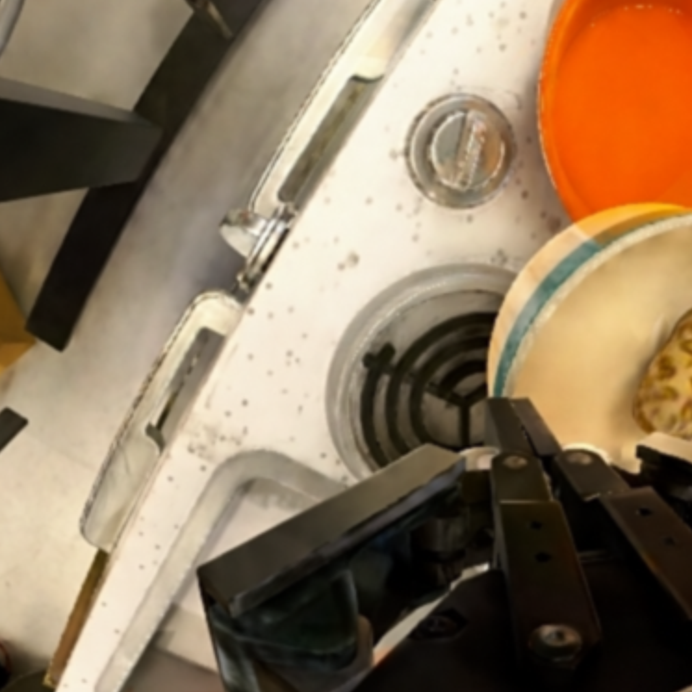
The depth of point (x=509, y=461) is 12.4 cm.
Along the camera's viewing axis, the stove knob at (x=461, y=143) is 25.6 cm out.
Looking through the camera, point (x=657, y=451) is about 11.4 cm away.
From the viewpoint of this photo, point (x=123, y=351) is 86.5 cm away.
